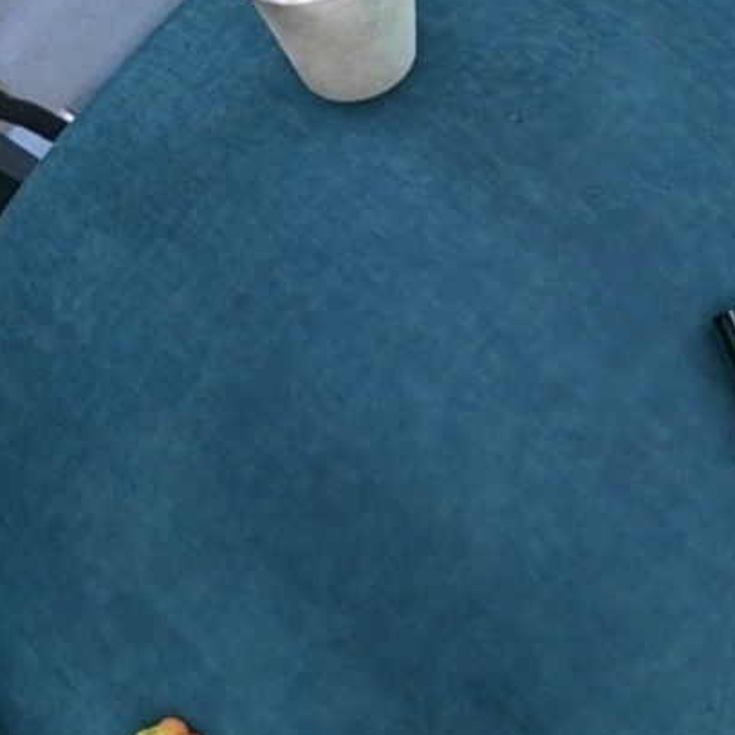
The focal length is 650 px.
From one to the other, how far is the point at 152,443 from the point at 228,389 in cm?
4.1

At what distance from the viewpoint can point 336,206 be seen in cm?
26.0

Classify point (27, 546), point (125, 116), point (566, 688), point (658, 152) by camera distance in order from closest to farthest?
1. point (566, 688)
2. point (658, 152)
3. point (27, 546)
4. point (125, 116)

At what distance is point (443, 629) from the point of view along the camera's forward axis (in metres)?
0.229

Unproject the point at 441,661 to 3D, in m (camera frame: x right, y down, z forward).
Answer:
(0.026, 0.111, 0.227)

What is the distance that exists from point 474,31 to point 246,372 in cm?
17.7

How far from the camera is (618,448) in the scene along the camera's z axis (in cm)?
22.7

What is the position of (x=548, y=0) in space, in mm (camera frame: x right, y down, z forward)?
(74, -172, 259)

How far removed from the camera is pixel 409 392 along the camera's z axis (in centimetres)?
24.4

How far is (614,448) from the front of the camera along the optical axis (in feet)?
0.744

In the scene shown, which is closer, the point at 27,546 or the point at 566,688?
the point at 566,688

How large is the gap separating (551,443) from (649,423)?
3.8 cm

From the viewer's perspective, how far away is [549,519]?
0.228m

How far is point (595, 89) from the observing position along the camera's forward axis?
0.817 feet

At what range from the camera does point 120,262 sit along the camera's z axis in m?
0.276

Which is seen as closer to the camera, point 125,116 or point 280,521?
point 280,521

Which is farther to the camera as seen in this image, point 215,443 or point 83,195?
point 83,195

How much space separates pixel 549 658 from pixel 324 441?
0.394 feet

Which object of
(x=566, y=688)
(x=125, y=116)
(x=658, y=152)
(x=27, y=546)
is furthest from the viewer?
(x=125, y=116)

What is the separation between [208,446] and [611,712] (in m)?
0.192

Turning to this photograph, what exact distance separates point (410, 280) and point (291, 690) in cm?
16.9

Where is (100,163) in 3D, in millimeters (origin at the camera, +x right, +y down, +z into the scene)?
(-130, -100, 286)

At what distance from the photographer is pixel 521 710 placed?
219 mm
